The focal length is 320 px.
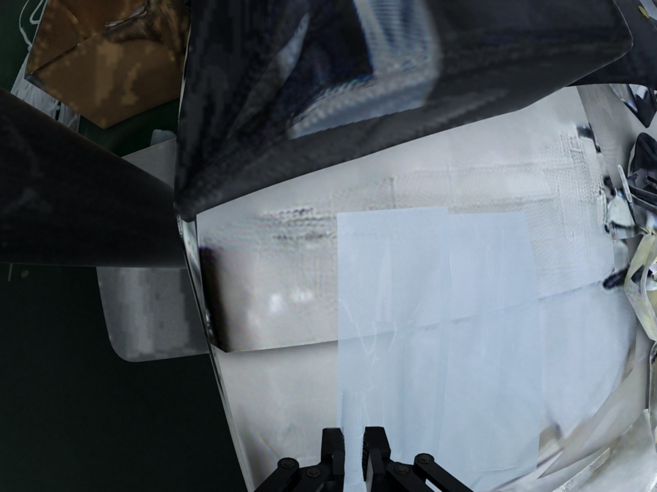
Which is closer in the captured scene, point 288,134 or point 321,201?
point 288,134

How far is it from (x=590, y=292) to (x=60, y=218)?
404mm

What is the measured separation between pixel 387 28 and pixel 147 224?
0.313 m

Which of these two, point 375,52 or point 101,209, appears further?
point 101,209

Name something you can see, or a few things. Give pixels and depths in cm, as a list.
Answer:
- speckled strip (583, 476): 16.7 cm

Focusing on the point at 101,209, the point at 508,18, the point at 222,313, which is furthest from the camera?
the point at 101,209

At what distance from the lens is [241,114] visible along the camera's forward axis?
130 mm

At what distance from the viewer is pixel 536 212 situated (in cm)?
18.3

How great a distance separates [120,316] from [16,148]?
589 millimetres

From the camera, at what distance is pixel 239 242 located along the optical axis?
18.1 cm

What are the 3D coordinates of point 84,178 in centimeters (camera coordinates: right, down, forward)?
(-19.7, -5.5, 20.6)

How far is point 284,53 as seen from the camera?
0.117 metres

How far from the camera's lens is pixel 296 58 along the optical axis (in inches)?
4.72

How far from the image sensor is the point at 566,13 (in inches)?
3.68

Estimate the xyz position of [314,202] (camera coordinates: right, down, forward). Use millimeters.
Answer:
(-8, -25, 183)

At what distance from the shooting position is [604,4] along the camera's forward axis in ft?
0.288

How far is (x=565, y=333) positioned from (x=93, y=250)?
1.319 ft

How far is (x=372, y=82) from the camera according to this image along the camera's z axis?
4.48 inches
